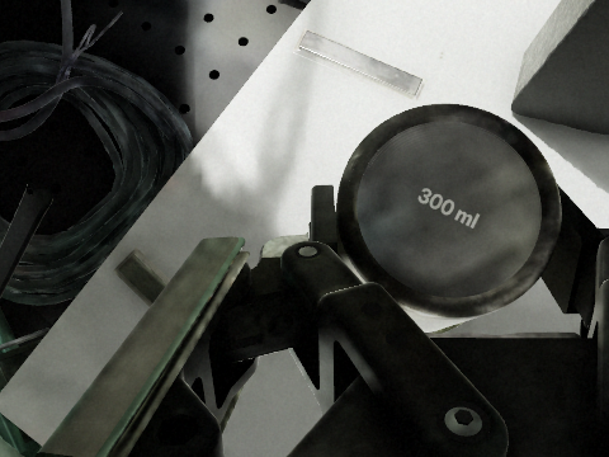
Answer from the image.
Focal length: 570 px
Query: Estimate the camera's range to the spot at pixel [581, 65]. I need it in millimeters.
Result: 208
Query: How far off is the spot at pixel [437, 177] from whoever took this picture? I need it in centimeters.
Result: 14.6
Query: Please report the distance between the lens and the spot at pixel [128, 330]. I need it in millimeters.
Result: 239
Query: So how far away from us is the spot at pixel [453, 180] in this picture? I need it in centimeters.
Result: 14.6
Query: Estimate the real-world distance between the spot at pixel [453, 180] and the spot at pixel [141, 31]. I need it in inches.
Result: 9.6
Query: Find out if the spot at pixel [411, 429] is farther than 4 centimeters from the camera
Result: Yep.
